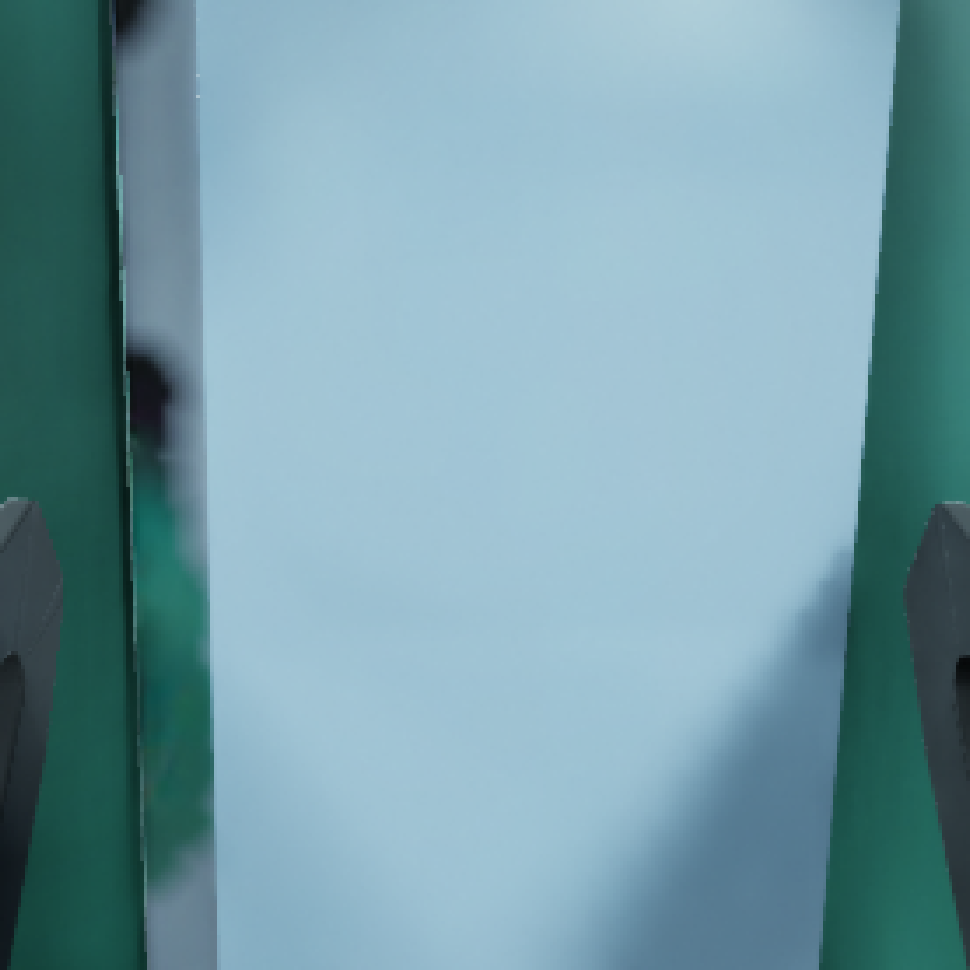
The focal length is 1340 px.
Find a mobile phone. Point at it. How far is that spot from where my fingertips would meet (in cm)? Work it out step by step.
Where the fingertips would meet: at (485, 540), depth ≈ 13.6 cm
Mobile phone: at (485, 891), depth ≈ 14.9 cm
Ahead = object depth - fingertip depth = 14.9 - 13.6 = 1.3 cm
Right of the fingertips ≈ 0.0 cm
Down from the fingertips ≈ 4.0 cm
Distance = sqrt(ahead^2 + right^2 + down^2) = sqrt(1.3^2 + 0.0^2 + 4.0^2) = 4.2 cm
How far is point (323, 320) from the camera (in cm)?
13.6
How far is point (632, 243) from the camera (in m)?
0.134
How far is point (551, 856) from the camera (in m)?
0.148
